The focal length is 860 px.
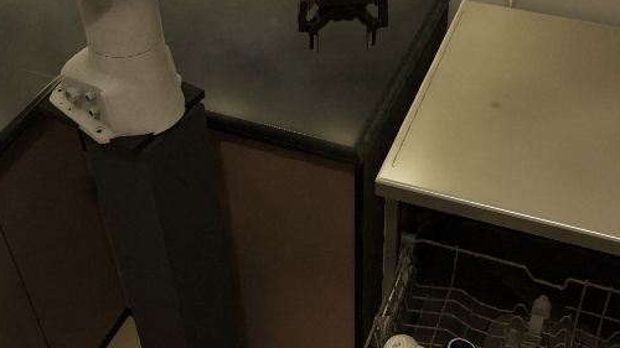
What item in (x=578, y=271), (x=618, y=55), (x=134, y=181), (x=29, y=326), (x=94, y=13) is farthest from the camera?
(x=578, y=271)

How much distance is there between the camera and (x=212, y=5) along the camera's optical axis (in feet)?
6.01

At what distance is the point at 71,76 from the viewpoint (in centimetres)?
132.2

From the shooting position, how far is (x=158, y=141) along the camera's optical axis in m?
1.32

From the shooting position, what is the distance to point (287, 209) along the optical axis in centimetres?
170.2

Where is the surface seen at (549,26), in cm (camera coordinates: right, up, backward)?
(48.9, 30.1, -173.7)

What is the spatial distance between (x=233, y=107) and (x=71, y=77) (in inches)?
13.54

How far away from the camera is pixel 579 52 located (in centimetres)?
166.9

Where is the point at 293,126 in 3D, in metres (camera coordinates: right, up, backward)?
(-0.030, 0.084, -1.534)

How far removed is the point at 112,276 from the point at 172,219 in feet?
2.42

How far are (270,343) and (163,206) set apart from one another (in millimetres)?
759

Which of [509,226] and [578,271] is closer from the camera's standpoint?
[509,226]

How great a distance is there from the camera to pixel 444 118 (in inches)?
60.63

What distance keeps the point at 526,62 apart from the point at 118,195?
2.648 ft

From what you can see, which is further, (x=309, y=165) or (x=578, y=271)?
(x=578, y=271)

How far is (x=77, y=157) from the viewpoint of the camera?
1836 mm

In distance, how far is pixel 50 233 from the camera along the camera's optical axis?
71.47 inches

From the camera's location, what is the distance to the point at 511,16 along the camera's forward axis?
69.58 inches

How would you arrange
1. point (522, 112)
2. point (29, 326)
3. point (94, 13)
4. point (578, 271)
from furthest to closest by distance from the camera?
point (578, 271)
point (29, 326)
point (522, 112)
point (94, 13)

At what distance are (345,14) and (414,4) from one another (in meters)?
0.51

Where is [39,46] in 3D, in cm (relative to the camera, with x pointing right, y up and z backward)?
(-54.8, 25.9, -174.3)

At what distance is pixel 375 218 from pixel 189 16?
0.58 m

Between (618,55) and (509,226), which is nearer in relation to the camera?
(509,226)
